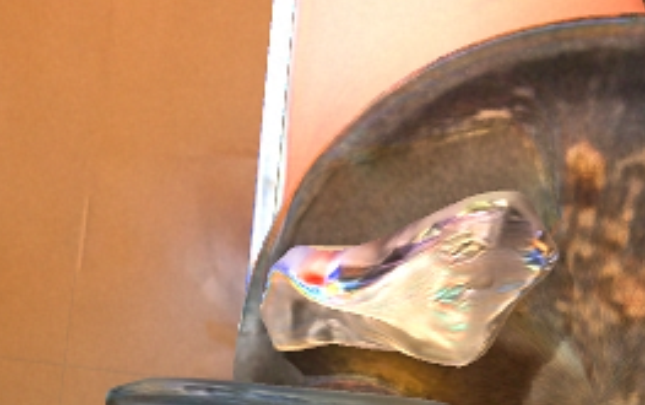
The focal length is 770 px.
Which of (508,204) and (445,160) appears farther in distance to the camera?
(445,160)

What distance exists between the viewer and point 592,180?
36.1 cm

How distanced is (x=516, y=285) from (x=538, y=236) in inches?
0.95

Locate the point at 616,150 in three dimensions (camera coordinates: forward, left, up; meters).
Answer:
(0.357, -0.138, 0.024)

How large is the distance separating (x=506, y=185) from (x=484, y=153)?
1.9 centimetres

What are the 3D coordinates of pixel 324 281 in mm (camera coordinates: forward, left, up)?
(310, -1, -32)

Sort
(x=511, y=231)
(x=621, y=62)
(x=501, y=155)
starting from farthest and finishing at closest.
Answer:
(x=501, y=155) → (x=621, y=62) → (x=511, y=231)

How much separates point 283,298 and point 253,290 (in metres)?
0.036

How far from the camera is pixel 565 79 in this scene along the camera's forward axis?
359mm

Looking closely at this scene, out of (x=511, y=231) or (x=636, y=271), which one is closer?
(x=511, y=231)

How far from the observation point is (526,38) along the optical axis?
1.176 feet

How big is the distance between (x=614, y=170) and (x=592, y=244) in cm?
3.6

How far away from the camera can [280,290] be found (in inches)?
13.95

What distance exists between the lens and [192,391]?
348 millimetres

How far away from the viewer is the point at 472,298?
0.323 metres

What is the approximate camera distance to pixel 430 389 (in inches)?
14.72

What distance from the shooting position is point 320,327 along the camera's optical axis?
36.2 centimetres
